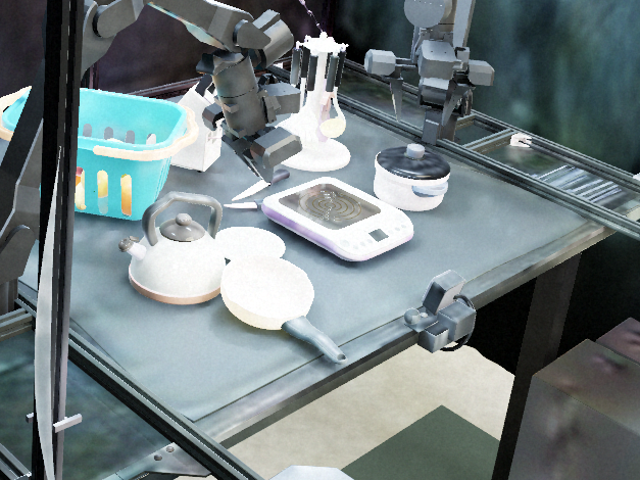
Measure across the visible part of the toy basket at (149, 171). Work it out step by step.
Real size ~ 18.5 cm
Edges: (123, 218), (141, 97)
Size in the image = sqrt((141 - 123)**2 + (218 - 97)**2) = 122 px
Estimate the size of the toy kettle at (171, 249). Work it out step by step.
Real size ~ 13.5 cm
Edges: (168, 193), (174, 304)
Size in the image = sqrt((174 - 168)**2 + (304 - 193)**2) = 111 px
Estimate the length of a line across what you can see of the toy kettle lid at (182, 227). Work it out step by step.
Real size ~ 5.6 cm
Edges: (159, 227), (204, 227)
Size in the image = 204 - 159 = 45 px
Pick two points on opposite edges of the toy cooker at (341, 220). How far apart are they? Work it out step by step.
Real size ~ 18.8 cm
Edges: (283, 191), (395, 247)
Size in the image = sqrt((395 - 283)**2 + (247 - 191)**2) = 125 px
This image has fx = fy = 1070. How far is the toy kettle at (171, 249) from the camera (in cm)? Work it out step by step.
Distance from the camera = focal length * real size / size in the image = 1070 * 13.5 / 111 = 130.1 cm
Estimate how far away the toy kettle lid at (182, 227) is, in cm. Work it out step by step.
Distance from the camera = focal length * real size / size in the image = 1070 * 5.6 / 45 = 133.2 cm
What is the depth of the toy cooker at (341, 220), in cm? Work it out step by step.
Distance from the camera = focal length * real size / size in the image = 1070 * 18.8 / 125 = 160.9 cm
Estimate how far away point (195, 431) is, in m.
1.06
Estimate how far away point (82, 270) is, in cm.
135.3
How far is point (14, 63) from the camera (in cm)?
170.6
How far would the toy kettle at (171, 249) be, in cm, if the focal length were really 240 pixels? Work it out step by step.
Distance from the camera = focal length * real size / size in the image = 240 * 13.5 / 111 = 29.2 cm
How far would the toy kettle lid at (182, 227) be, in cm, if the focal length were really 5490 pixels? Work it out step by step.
Distance from the camera = focal length * real size / size in the image = 5490 * 5.6 / 45 = 683.2 cm
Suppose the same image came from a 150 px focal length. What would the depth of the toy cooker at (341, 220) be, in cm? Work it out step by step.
Distance from the camera = focal length * real size / size in the image = 150 * 18.8 / 125 = 22.6 cm
